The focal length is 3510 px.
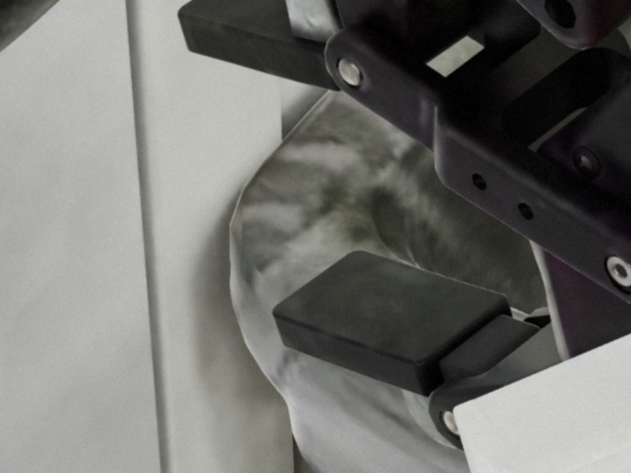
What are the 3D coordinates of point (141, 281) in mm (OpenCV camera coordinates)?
(-45, 12, 898)

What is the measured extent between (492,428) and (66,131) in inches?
18.33

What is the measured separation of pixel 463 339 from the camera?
0.559 m

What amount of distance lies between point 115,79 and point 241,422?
15.9 centimetres

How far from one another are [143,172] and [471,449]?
49.9cm

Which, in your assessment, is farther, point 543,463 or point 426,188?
point 426,188

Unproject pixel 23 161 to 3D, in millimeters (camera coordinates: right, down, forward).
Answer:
(-69, -18, 829)

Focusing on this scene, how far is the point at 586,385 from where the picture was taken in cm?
38.4

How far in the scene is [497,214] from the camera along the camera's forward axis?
502mm

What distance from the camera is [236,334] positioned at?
949mm

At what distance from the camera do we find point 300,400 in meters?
0.902

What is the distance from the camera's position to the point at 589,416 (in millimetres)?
379

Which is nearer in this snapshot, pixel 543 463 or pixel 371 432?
pixel 543 463

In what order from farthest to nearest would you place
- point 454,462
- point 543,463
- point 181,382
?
point 181,382 > point 454,462 > point 543,463

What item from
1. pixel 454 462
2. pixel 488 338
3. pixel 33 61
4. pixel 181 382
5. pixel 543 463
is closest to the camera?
pixel 543 463

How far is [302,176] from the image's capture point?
912 mm

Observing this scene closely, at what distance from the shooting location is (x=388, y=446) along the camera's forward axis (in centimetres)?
89.0

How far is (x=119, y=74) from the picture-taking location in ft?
2.775

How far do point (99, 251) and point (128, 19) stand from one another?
6.4 cm

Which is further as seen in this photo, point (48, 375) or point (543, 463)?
point (48, 375)

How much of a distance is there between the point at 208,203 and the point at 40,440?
7.5cm

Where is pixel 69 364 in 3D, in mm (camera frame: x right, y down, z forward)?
(-62, 32, 888)

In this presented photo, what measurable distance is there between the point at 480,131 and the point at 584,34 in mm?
33
